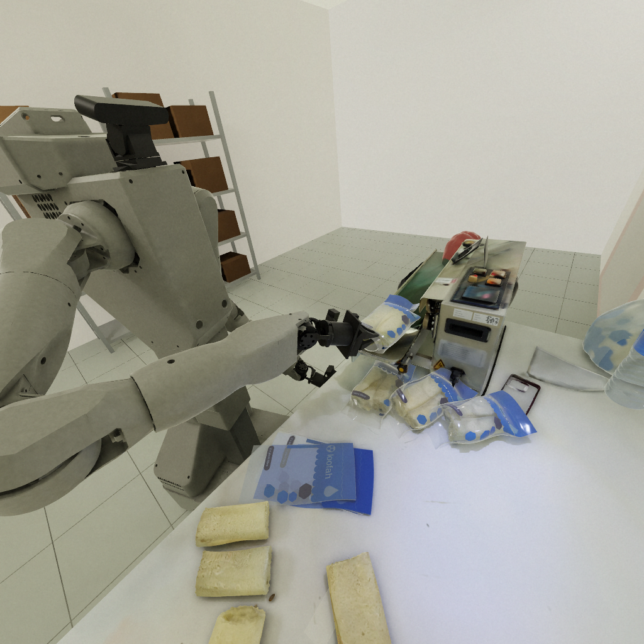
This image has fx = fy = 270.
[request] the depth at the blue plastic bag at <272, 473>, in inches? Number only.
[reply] 25.0
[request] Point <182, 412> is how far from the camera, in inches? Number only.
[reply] 15.4
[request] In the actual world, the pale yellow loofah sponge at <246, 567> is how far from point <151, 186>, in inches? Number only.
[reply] 30.7
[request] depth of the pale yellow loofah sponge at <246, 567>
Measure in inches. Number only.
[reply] 18.7
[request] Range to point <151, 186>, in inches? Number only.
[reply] 23.4
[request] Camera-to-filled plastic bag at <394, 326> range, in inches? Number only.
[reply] 28.4
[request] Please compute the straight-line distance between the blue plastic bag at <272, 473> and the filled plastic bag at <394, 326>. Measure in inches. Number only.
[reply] 18.7
